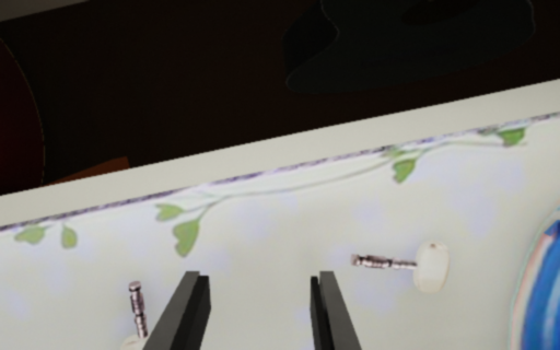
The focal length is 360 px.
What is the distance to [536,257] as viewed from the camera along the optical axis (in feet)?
0.509

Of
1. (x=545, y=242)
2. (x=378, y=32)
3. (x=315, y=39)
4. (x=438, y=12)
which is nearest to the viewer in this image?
(x=545, y=242)

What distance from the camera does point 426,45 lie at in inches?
22.19

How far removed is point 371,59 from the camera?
0.587 metres

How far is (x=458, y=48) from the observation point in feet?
1.979

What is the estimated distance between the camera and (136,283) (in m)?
0.159

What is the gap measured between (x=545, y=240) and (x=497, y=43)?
0.570m

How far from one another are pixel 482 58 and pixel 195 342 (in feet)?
2.498

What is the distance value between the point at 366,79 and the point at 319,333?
26.89 inches

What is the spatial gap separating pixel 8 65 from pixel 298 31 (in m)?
0.596

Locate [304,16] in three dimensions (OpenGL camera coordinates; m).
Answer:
(0.037, 0.240, -0.552)

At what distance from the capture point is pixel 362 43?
0.516 metres

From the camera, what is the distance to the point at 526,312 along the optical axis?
6.14 inches

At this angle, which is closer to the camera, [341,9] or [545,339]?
[545,339]

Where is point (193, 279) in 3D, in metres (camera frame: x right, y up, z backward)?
(-0.025, -0.030, -0.105)

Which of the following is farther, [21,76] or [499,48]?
[21,76]

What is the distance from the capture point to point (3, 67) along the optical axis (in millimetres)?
721

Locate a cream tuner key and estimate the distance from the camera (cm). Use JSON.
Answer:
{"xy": [429, 273], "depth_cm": 15.5}
